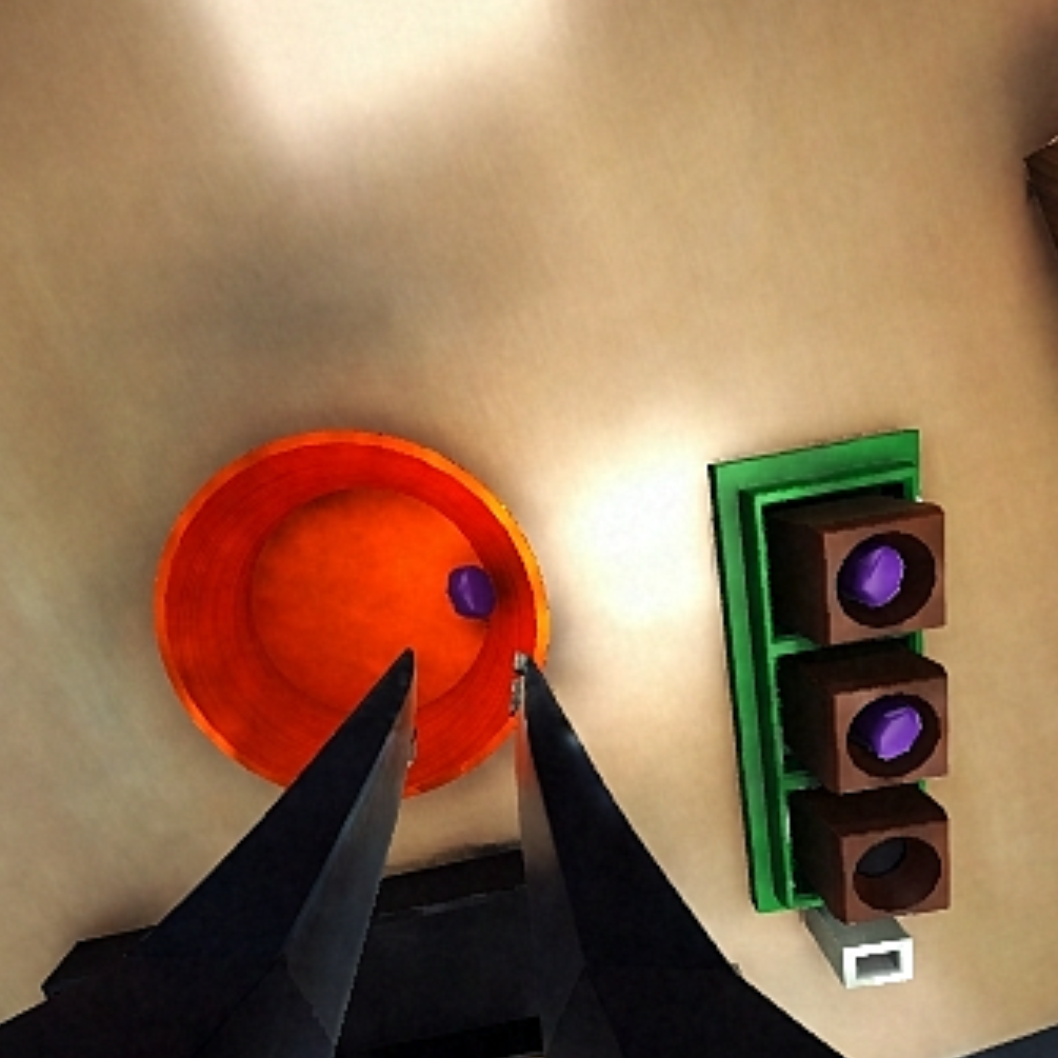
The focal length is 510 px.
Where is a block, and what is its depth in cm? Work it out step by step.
Position in the image: (797, 538)
Endpoints: (852, 499), (863, 641)
Size in the image = sqrt((863 - 852)^2 + (641 - 499)^2) = 142 px
Physical size: about 3.5 cm
Depth = focal length * physical size / size in the image = 510 * 3.5 / 142 = 12.6 cm
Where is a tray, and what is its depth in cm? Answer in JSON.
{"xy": [816, 484], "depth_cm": 12.9}
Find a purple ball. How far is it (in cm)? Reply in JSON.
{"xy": [863, 576], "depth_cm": 11.7}
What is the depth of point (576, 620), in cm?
14.9
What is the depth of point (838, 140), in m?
0.12
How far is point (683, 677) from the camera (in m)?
0.15
